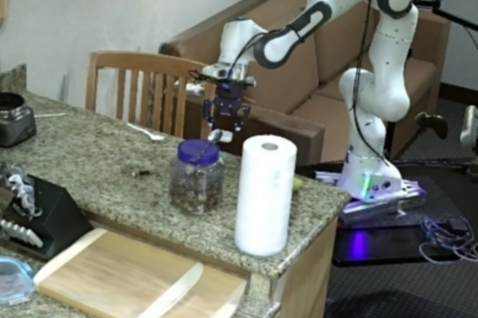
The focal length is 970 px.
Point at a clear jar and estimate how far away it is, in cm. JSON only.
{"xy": [205, 181], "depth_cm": 258.1}
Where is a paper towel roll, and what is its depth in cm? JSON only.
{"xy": [269, 227], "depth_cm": 242.7}
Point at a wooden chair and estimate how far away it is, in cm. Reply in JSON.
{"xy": [128, 61], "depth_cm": 351.4}
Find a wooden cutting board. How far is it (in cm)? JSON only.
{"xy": [187, 316], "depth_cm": 236.5}
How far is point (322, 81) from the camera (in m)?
4.71
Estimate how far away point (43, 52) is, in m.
3.41
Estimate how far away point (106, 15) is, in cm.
370.1
